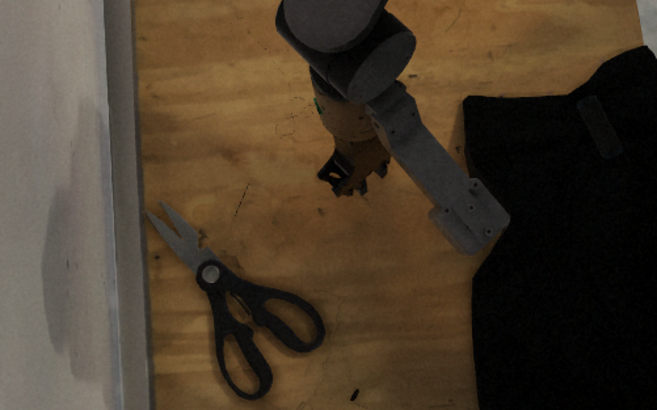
Give me the range from the camera to the small black cylinder located at [614, 147]. (Unit: cm) No need to be exact.
83 cm
How far does the camera sit from the point at [384, 39]? (Unit: cm) No need to be exact.
55 cm
Determine whether the black handled scissors located at [196, 257] is located at a distance greater than 180 cm from the camera. Reply YES or NO.
NO
What depth does the camera see the point at [192, 265] at? (Unit: cm) No need to be exact.
85 cm
Estimate the camera's range to the point at [614, 324]. (Unit: cm) No need to be exact.
81 cm
